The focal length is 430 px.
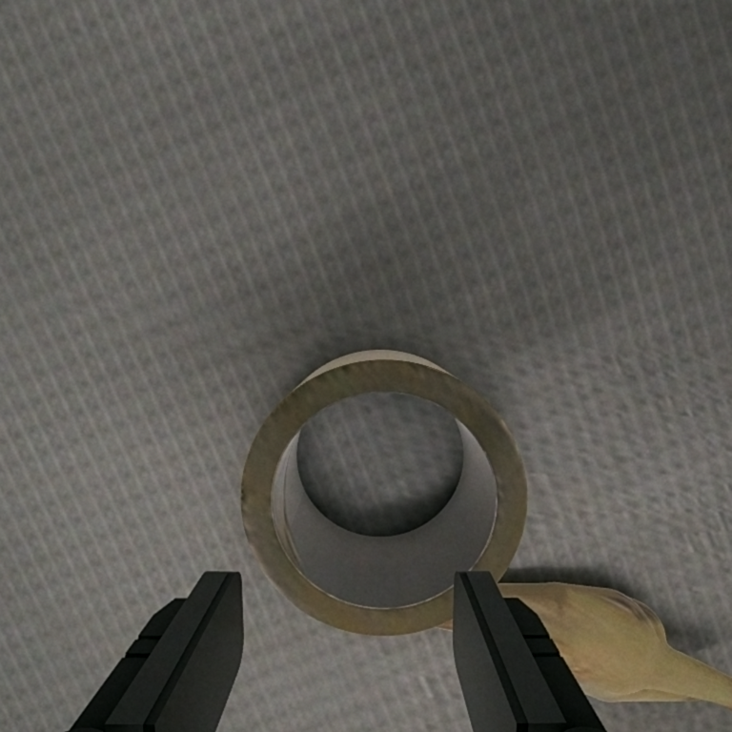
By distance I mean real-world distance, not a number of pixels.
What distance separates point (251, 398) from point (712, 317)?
8.26 inches

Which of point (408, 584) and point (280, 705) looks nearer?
point (408, 584)

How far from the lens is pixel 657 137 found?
7.28 inches

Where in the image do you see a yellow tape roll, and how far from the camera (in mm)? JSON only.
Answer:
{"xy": [418, 572], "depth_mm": 170}

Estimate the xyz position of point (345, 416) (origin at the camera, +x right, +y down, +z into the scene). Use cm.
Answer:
(-0.9, 2.3, 19.8)

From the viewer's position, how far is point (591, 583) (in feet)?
0.676

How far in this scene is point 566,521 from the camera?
7.99 inches

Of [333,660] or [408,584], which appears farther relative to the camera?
[333,660]

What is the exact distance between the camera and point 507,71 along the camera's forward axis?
183 millimetres

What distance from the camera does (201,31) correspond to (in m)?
0.182

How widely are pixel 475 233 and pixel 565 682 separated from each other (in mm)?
163

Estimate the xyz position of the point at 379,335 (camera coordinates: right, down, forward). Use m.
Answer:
(0.006, -0.014, 0.194)

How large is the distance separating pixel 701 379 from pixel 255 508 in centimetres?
20.0

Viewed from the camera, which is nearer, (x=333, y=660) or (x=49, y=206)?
(x=49, y=206)

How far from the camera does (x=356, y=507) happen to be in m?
0.203

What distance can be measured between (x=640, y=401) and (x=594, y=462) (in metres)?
0.034

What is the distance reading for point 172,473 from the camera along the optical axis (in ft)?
0.662

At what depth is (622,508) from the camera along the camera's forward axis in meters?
0.202
